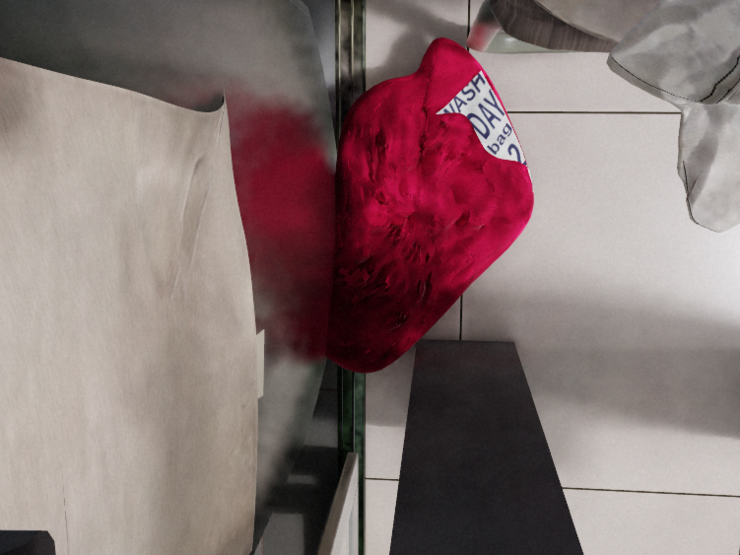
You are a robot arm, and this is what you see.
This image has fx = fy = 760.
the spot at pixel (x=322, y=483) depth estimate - 117.3 centimeters
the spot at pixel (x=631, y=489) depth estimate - 112.7 centimeters
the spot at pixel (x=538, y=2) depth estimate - 61.8 centimeters
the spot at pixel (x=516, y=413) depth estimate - 82.2 centimeters
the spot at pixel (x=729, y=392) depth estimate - 108.5 centimeters
